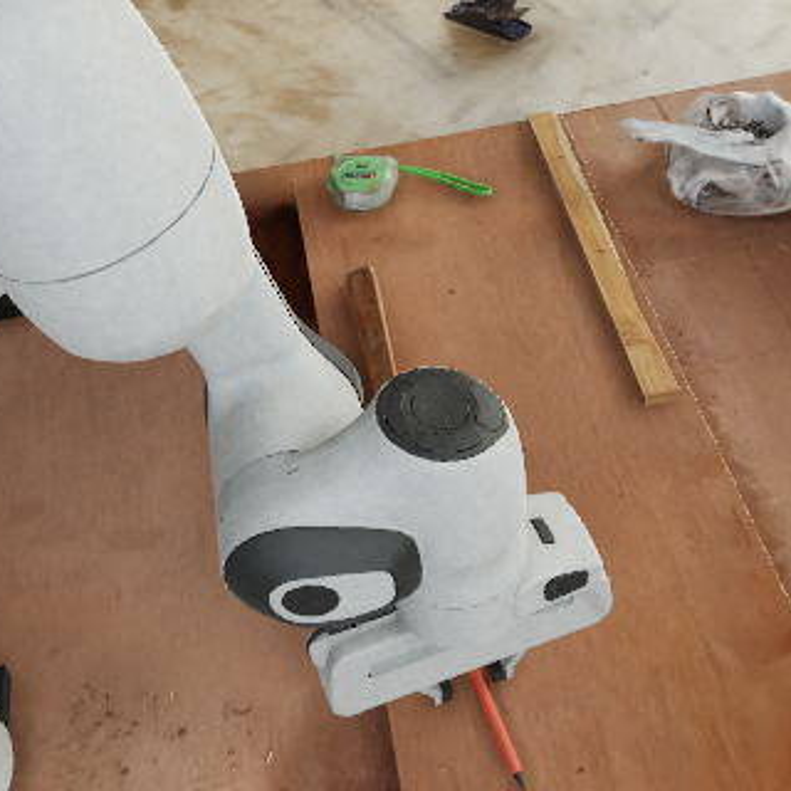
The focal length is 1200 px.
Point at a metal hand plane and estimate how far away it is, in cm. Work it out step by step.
Pixel: (505, 13)
Opposite edges: (450, 21), (524, 21)
Size in pixels = 524 − 450 = 74 px
Actual size ≈ 10.5 cm
Distance = focal length × actual size / size in pixels = 1200 × 10.5 / 74 = 170.3 cm
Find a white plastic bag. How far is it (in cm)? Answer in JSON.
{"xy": [727, 164], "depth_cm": 121.3}
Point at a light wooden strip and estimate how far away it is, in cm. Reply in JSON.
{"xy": [614, 300], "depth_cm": 108.9}
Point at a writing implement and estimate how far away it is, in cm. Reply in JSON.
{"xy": [475, 681], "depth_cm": 85.1}
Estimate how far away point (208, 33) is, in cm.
177.7
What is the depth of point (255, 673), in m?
0.93
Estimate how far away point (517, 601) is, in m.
0.72
